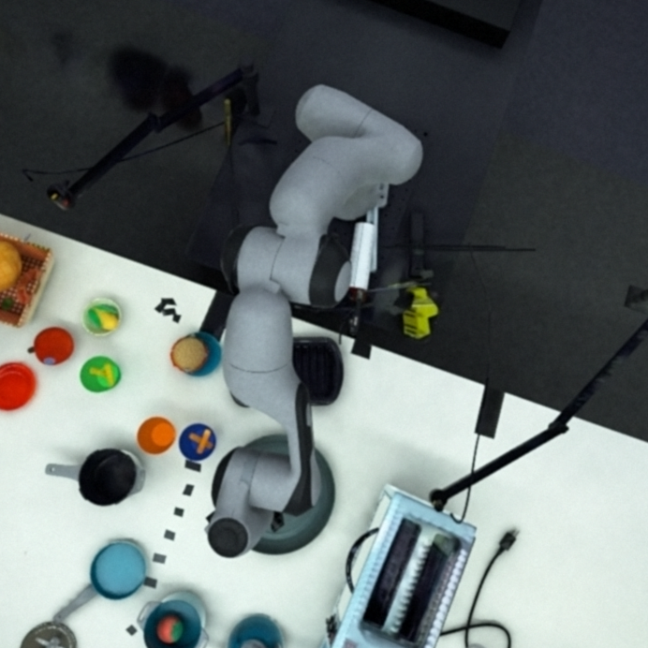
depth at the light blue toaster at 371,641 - 1.36 m
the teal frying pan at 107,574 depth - 1.55 m
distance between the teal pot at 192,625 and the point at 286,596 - 0.20 m
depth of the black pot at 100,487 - 1.57 m
